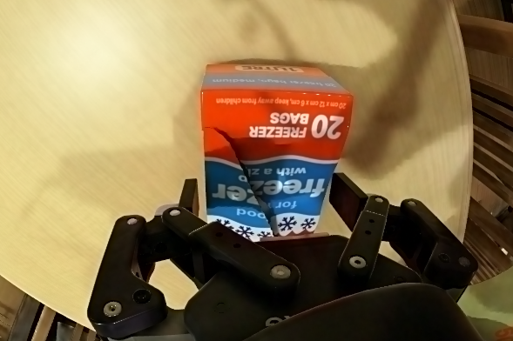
Which way should you move, and how far in each direction, so you point directly at the spot at pixel (433, 117)? (Unit: inches)
6.3 inches to the right, 1.9 inches up
Which way should you move, and how far in each direction, so you point directly at the spot at pixel (239, 52)? (Unit: inches)
0.6 inches to the left, 3.2 inches up
Which way should you move, and how far in each direction, so you point directly at the spot at pixel (292, 12)? (Unit: inches)
0.6 inches to the right, 4.3 inches up
How far ahead of your fingertips is the spot at pixel (433, 117), counting only the way the gripper faces? (Unit: inches)
0.9 inches
